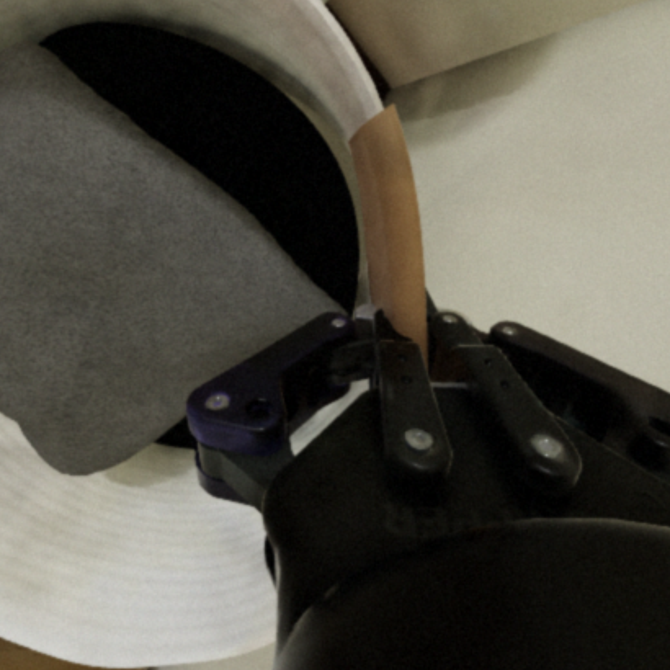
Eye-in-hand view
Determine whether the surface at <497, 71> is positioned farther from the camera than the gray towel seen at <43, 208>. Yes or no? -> Yes.
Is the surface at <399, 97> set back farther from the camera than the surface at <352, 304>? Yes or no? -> Yes.
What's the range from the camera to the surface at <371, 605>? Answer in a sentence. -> The surface at <371, 605> sits 0.044 m from the camera.
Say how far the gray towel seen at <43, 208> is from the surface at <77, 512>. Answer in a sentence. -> In the real scene, the gray towel seen at <43, 208> and the surface at <77, 512> are separated by 0.266 m, point to point.
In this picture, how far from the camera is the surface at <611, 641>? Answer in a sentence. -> The surface at <611, 641> is at a depth of 0.034 m.
